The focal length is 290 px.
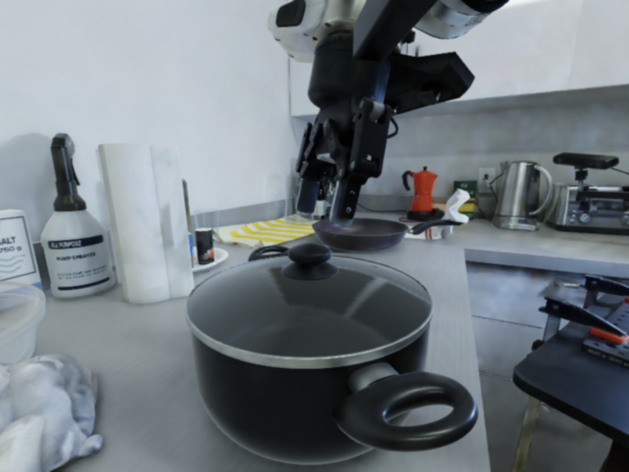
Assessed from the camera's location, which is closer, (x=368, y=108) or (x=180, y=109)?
(x=368, y=108)

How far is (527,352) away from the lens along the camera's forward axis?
35.84 inches

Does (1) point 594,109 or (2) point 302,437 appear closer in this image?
(2) point 302,437

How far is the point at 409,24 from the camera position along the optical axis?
0.14m

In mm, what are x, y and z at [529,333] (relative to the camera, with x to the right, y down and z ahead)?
(663, 299, 896)

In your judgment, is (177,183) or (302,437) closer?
(302,437)

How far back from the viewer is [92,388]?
297 mm

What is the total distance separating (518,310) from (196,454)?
0.98 m

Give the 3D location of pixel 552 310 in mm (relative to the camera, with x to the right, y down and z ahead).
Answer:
(402, 125, 491)

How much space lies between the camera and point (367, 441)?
5.63 inches

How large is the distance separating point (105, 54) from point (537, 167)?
1.41 m

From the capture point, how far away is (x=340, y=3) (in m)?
0.24

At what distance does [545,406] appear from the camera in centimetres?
91.9

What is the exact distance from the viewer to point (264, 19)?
1.18 metres

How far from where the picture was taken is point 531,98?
1105 mm

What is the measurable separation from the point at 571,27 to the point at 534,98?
0.735ft

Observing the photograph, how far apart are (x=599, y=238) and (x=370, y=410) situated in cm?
128.7
